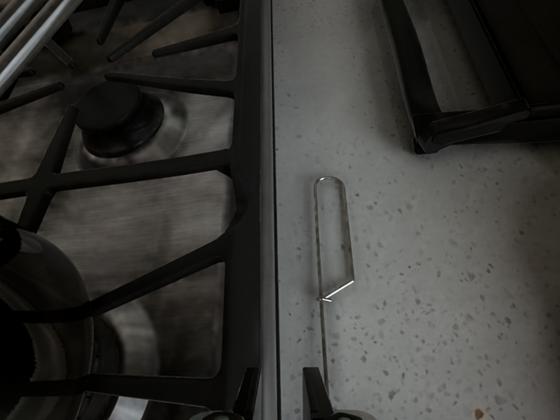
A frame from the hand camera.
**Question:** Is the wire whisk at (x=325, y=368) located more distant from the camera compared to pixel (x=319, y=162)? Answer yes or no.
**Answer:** No.

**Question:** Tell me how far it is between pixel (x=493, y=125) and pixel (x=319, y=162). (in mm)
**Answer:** That's roughly 113 millimetres.

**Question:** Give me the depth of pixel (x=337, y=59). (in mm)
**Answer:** 303 millimetres from the camera.

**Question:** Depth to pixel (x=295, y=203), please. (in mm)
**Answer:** Maybe 238 millimetres.

